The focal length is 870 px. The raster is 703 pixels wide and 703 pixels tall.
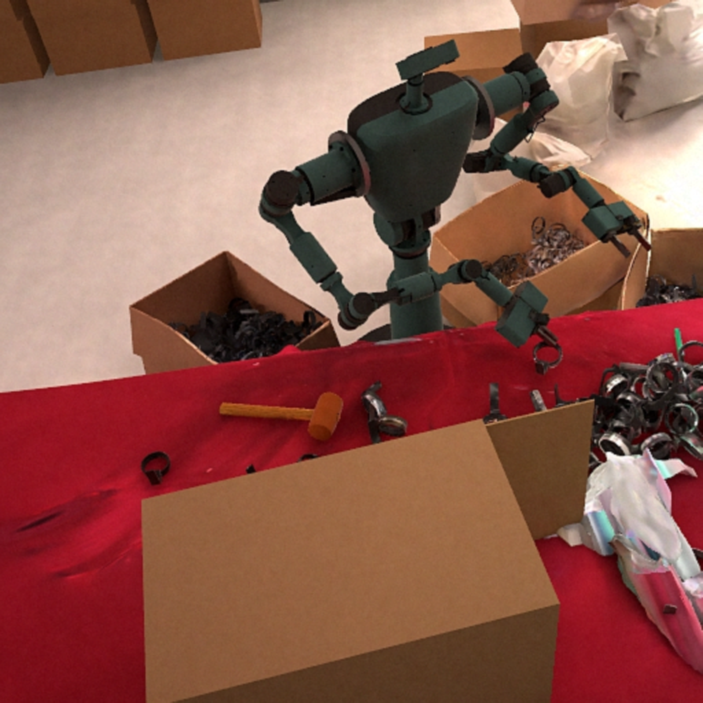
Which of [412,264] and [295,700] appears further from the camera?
[412,264]

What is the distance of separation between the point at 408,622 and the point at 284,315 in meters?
2.000

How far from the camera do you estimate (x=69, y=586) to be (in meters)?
1.900

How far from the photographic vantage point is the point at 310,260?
6.808 ft

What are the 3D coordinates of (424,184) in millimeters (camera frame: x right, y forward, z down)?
(186, 2196, -423)

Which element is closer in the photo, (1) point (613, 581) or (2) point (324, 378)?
(1) point (613, 581)

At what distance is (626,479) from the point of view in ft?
6.044

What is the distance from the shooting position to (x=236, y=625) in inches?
51.90

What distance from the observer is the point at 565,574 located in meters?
1.780

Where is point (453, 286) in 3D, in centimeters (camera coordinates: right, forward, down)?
(37.5, 317.1, -23.9)

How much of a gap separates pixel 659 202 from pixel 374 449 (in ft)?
9.063

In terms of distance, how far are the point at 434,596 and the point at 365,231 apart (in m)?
2.761

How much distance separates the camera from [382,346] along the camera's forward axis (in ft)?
7.630

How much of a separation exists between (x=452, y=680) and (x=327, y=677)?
0.722ft

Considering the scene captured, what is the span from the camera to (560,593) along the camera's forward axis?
1.751 m

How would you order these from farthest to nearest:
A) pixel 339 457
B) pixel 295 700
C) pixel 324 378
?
pixel 324 378 → pixel 339 457 → pixel 295 700

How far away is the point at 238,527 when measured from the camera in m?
1.447
